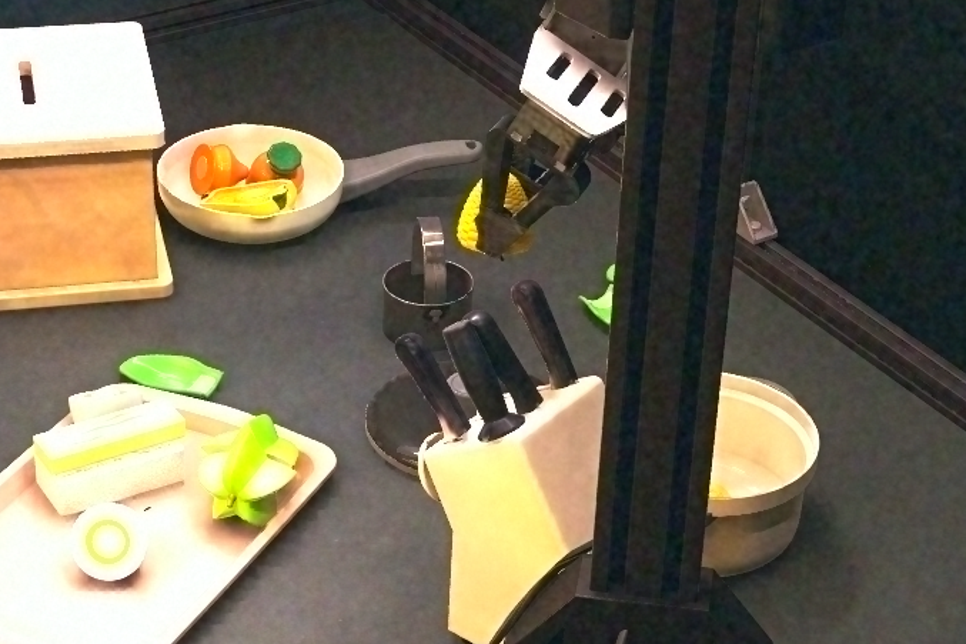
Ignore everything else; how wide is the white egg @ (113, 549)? I'd estimate 0.04 m.
